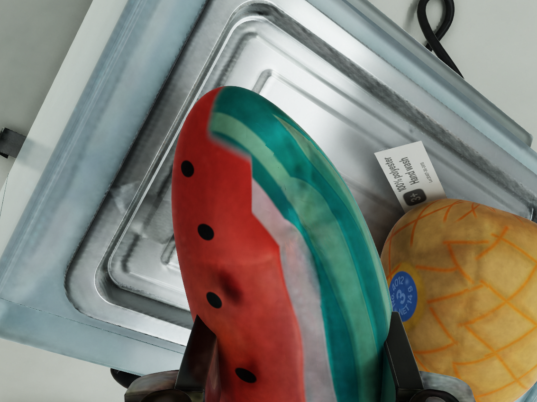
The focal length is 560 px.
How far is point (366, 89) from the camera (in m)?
0.247
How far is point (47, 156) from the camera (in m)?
0.213
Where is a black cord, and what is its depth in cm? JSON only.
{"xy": [434, 42], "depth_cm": 44.1}
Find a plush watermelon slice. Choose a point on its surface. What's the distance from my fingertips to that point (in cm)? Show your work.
Where the fingertips would meet: pixel (297, 336), depth ≈ 16.6 cm
Plush watermelon slice: pixel (288, 316), depth ≈ 13.4 cm
Forward = object depth - fingertip depth = 13.4 - 16.6 = -3.2 cm
Right of the fingertips ≈ -0.2 cm
Down from the fingertips ≈ -1.0 cm
Distance = √(forward² + right² + down²) = √((-3.2)² + (-0.2)² + (-1.0)²) = 3.4 cm
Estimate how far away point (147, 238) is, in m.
0.232
